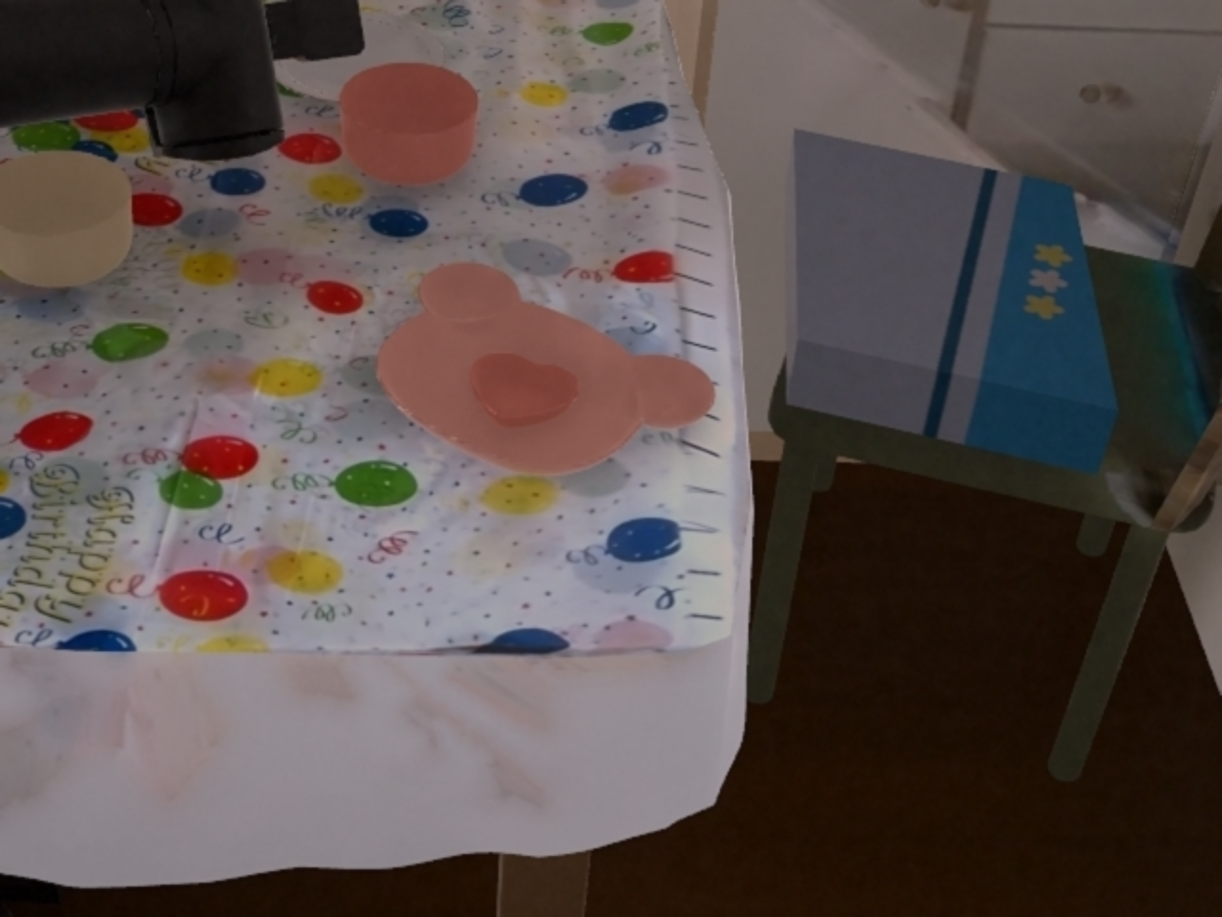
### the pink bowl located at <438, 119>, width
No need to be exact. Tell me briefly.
Approximately 0.1 m.

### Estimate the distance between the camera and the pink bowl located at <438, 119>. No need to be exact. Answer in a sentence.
It's roughly 1.5 m from the lens.

